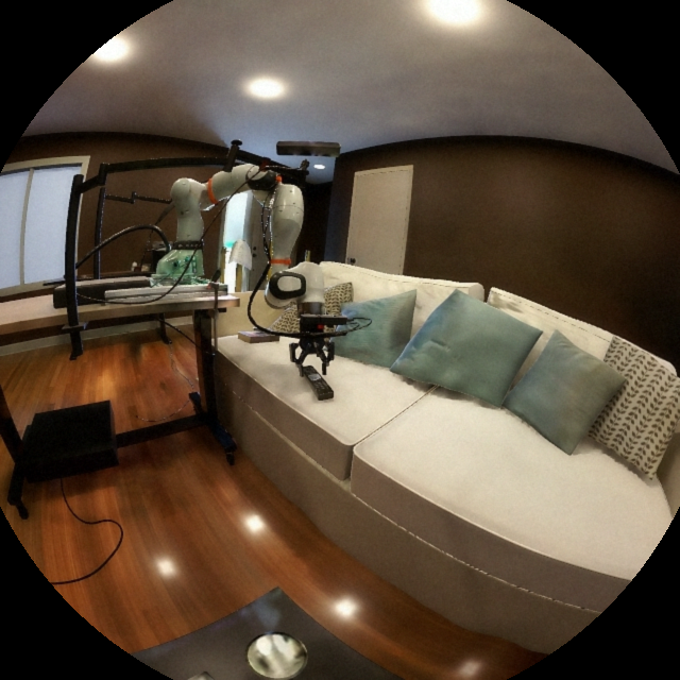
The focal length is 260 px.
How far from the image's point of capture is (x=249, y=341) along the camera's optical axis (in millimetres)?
1089

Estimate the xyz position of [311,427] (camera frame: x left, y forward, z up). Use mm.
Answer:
(74, 661, -232)

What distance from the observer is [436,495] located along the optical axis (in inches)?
16.60

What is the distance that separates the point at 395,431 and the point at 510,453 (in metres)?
0.31

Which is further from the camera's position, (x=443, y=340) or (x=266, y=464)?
(x=266, y=464)

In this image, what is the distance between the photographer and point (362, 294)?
1383 mm

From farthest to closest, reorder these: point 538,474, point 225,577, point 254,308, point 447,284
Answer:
1. point 254,308
2. point 447,284
3. point 225,577
4. point 538,474

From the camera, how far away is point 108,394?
123.8cm

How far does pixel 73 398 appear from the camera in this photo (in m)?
1.06

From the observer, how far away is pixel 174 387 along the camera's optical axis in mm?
1533

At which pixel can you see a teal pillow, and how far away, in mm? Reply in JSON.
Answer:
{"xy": [574, 387], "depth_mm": 546}

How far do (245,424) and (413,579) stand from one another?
832 mm

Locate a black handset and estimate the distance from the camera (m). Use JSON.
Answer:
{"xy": [327, 392], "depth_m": 0.722}

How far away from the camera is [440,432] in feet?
1.99

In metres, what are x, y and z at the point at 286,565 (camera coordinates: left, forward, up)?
(0.169, 0.592, -0.711)

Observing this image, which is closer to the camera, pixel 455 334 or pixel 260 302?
pixel 455 334

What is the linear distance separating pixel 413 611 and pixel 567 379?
83.8cm

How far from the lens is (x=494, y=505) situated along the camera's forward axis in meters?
0.37

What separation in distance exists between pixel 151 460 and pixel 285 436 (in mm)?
733
